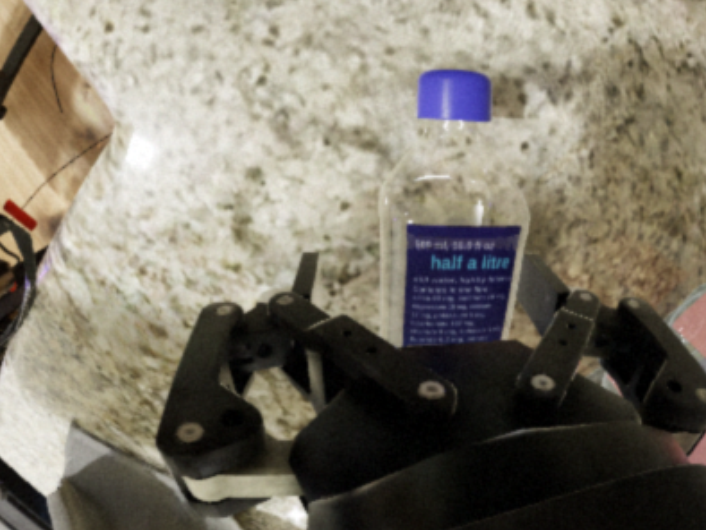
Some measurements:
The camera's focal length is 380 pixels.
Q: Could you check if the spot at pixel (353, 246) is closer to the camera than 8.4 cm? Yes or no?
A: no
Q: Tell me the distance from the camera to the spot at pixel (456, 437). (Unit: cm)
A: ~7.0 cm
Q: What depth does the camera see the spot at pixel (563, 346) at, in cm?
A: ~8.5 cm
Q: camera to the spot at pixel (246, 163) distance pls
(Unit: cm)
A: ~18.8 cm
Q: Roughly how far is the spot at pixel (353, 246) from the spot at pixel (232, 493) in the actual scene, in cm?
A: ~14.8 cm
Q: the depth at the spot at pixel (531, 167), in cm?
A: ~18.3 cm
